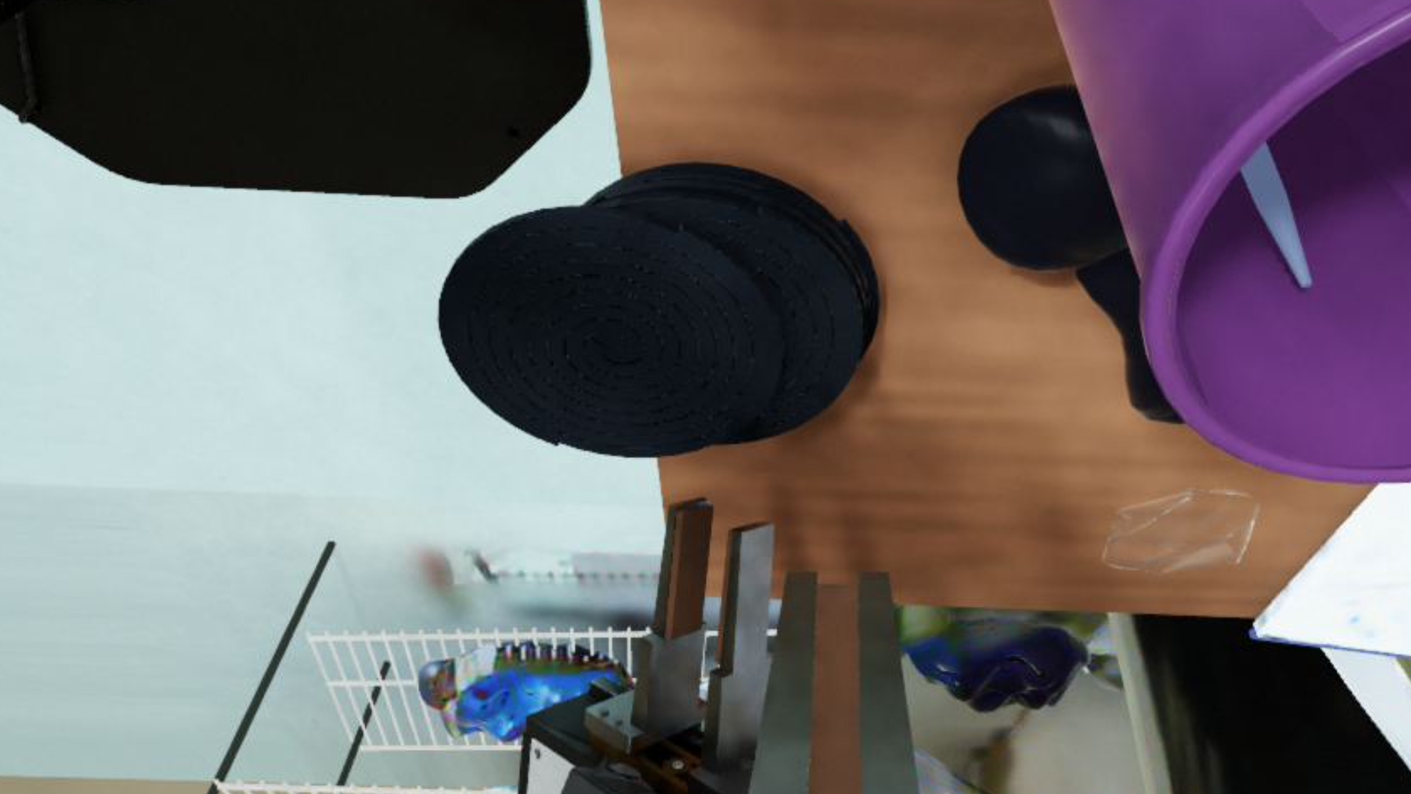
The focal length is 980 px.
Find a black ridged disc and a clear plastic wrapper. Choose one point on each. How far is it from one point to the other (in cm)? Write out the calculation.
Black ridged disc: at (616, 318), depth ≈ 33.6 cm
Clear plastic wrapper: at (1137, 525), depth ≈ 43.2 cm
Offset across the image ≈ 22.6 cm
Depth offset = 43.2 − 33.6 = 9.6 cm
Straight-line distance = √(offset across the image² + depth offset²) = √(22.6² + 9.6²) = 24.6 cm
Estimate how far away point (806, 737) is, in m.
0.10
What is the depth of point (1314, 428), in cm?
16.6
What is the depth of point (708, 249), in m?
0.32
